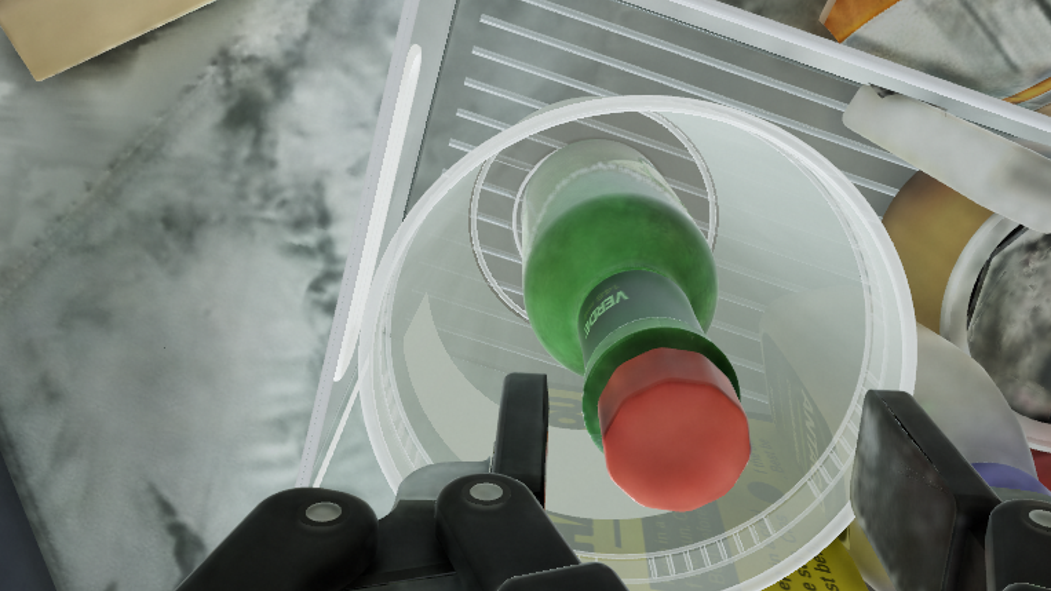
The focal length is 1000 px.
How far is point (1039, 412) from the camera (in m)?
0.29
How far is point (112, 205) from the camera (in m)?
0.34
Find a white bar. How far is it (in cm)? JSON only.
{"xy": [935, 132], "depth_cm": 26.9}
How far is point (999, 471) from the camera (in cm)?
22.1
